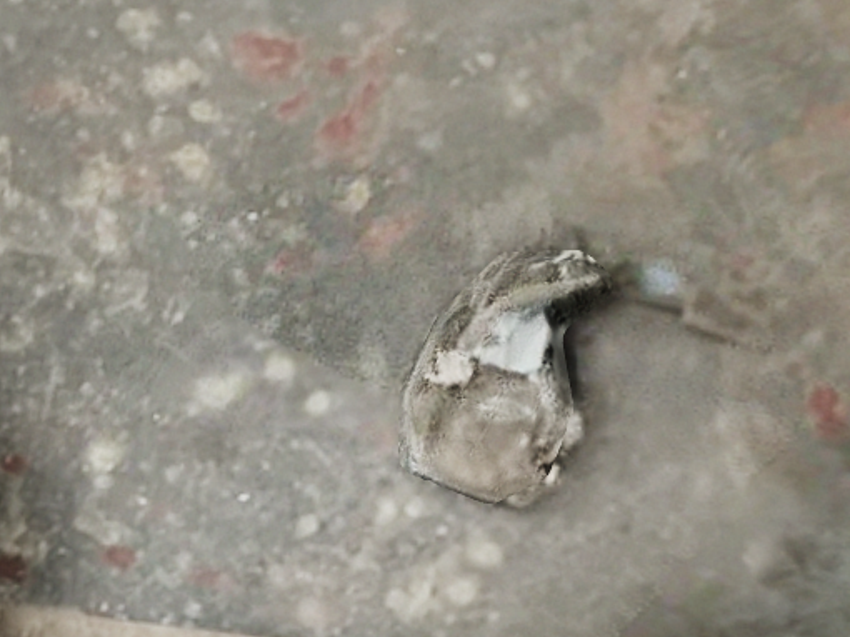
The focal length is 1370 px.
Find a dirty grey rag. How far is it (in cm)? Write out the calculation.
Location: (509, 386)
Opposite edges: (451, 490), (547, 252)
Apparent size = √((547 − 451)² + (490 − 252)²) = 257 px
Real size ≈ 10.6 cm
Distance = focal length × real size ÷ apparent size = 1370 × 10.6 ÷ 257 = 56.5 cm
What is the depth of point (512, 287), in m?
0.567
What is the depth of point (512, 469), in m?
0.554
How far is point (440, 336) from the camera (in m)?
0.561
